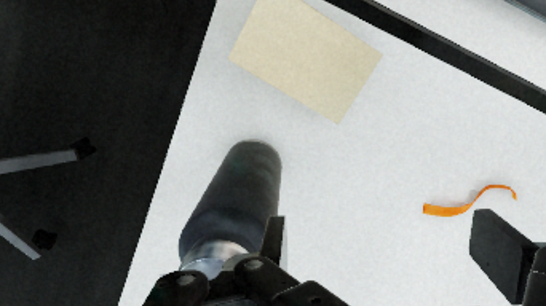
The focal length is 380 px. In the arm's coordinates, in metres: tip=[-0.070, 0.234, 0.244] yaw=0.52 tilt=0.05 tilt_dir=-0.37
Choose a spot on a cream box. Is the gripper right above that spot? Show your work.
Cream box: pixel (329, 54)
Where the gripper would land: (324, 114)
Gap right in the image: about 0.006 m
Gap up in the image: about 0.061 m
Image right, in the arm's axes = (cos(yaw), sin(yaw)) = (cos(0.52), sin(0.52)) = (0.868, 0.497)
Image up, in the arm's axes = (-sin(yaw), cos(yaw)) = (-0.497, 0.868)
Move = gap right * image right + gap up * image up = 0.006 * (0.868, 0.497) + 0.061 * (-0.497, 0.868) = (-0.025, 0.056) m
Target = tip + move = (-0.070, 0.234) + (-0.025, 0.056) = (-0.095, 0.290) m
Length of the move = sqrt((-0.025)^2 + 0.056^2) = 0.061 m
Lined up (within 0.02 m)? 0.061 >= 0.02, so no
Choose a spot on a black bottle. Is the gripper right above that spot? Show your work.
Black bottle: pixel (237, 209)
Where the gripper would land: (324, 114)
Gap right in the image: about -0.077 m
Gap up in the image: about -0.039 m
Image right, in the arm's axes = (cos(yaw), sin(yaw)) = (cos(0.52), sin(0.52)) = (0.868, 0.497)
Image up, in the arm's axes = (-sin(yaw), cos(yaw)) = (-0.497, 0.868)
Move = gap right * image right + gap up * image up = -0.077 * (0.868, 0.497) + (-0.039) * (-0.497, 0.868) = (-0.047, -0.072) m
Target = tip + move = (-0.070, 0.234) + (-0.047, -0.072) = (-0.117, 0.162) m
Length of the move = sqrt((-0.047)^2 + (-0.072)^2) = 0.086 m
Lined up (within 0.02 m)? 0.086 >= 0.02, so no
